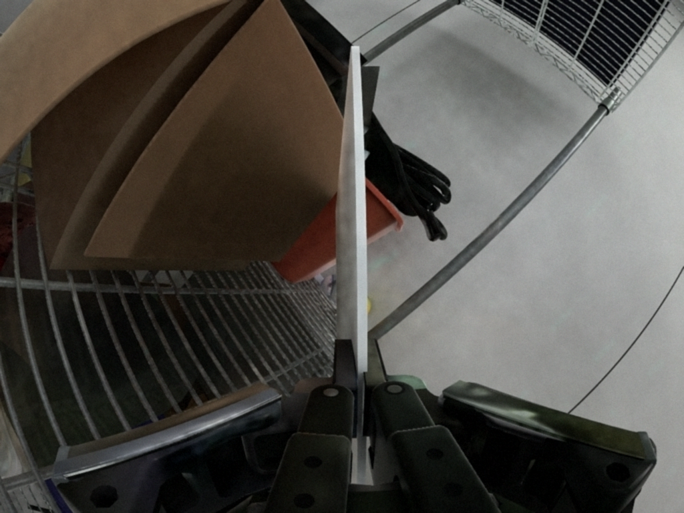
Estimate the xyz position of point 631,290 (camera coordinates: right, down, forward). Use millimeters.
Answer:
(677, 80, 466)

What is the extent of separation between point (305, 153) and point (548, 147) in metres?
0.65

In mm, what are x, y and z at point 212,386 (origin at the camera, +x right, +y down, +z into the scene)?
(-93, 93, 186)

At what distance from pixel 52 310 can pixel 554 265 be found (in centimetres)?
75.6

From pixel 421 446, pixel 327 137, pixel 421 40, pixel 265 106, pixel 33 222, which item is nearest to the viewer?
pixel 421 446

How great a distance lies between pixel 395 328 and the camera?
625mm

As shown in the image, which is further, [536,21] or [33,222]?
[536,21]

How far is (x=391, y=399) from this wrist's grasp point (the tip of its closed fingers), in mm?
51

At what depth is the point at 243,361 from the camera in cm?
67.9

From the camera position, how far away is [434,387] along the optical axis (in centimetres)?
58.2

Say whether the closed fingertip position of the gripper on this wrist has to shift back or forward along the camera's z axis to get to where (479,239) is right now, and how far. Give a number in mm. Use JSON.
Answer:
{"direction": "forward", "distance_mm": 398}

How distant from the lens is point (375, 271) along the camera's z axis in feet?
2.15

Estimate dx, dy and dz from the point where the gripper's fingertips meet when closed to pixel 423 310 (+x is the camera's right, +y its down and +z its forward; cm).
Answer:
(16.8, 7.1, 49.5)

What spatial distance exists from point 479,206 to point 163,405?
773 mm

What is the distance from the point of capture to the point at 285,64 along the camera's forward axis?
5.36 inches

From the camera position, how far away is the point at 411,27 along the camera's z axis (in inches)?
23.56

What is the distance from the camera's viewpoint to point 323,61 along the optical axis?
304 mm

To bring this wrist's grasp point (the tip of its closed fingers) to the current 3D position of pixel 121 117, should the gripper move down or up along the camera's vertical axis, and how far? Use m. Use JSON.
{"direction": "up", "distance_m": 0.112}

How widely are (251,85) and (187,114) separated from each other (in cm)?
3.7

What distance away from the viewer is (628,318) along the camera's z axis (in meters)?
0.46

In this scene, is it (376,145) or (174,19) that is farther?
(376,145)

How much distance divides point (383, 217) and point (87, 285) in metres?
0.35

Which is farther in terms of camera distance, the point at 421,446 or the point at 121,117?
the point at 121,117

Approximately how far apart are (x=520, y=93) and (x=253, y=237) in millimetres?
756

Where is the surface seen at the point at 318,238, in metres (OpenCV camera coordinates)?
(-0.034, -0.026, 0.433)

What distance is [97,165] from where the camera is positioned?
0.11 metres

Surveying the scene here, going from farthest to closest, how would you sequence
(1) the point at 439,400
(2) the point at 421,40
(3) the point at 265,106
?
(2) the point at 421,40, (3) the point at 265,106, (1) the point at 439,400
